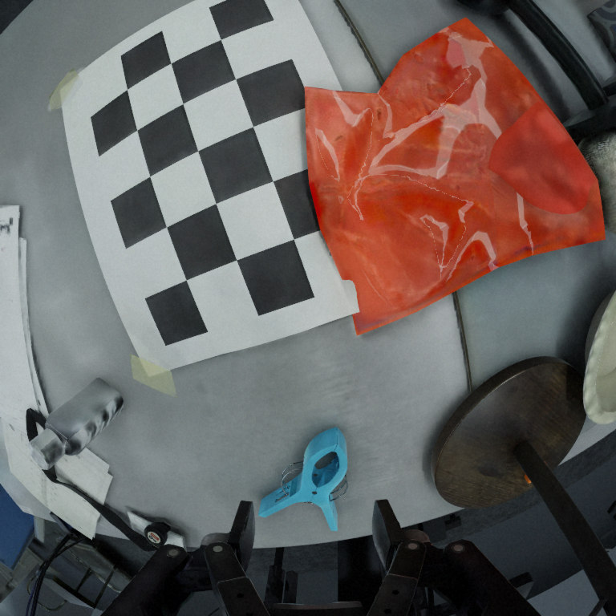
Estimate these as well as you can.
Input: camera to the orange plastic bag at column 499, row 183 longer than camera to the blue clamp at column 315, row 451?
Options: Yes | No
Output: No
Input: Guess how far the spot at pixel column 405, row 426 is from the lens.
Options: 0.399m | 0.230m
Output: 0.230m
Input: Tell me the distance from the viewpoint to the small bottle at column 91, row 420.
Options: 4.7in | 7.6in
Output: 7.6in
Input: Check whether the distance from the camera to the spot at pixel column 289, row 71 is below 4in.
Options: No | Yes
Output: No
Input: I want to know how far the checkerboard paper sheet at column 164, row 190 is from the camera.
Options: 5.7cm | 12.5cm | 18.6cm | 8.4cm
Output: 18.6cm
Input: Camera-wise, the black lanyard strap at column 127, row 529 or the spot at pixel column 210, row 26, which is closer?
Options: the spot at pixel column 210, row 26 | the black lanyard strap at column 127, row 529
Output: the spot at pixel column 210, row 26
